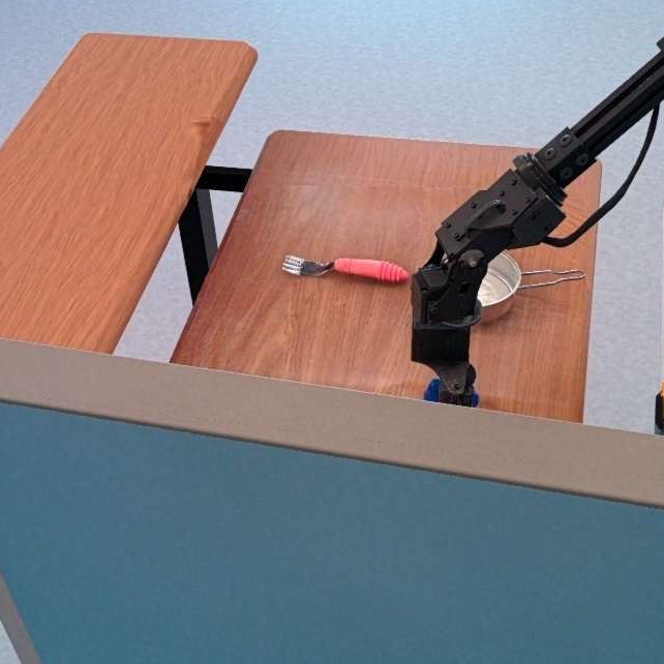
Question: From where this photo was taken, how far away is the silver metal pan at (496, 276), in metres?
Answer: Maybe 1.15 meters.

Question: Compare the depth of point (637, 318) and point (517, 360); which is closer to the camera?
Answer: That would be point (517, 360).

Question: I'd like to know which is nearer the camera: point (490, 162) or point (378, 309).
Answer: I'd say point (378, 309).

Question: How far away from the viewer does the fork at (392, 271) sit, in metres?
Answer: It's about 1.15 meters away.

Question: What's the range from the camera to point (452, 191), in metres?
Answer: Point (452, 191) sits about 1.27 meters away.

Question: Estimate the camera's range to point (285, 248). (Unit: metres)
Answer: Approximately 1.20 meters.

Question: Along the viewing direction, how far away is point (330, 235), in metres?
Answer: 1.22 meters, roughly.

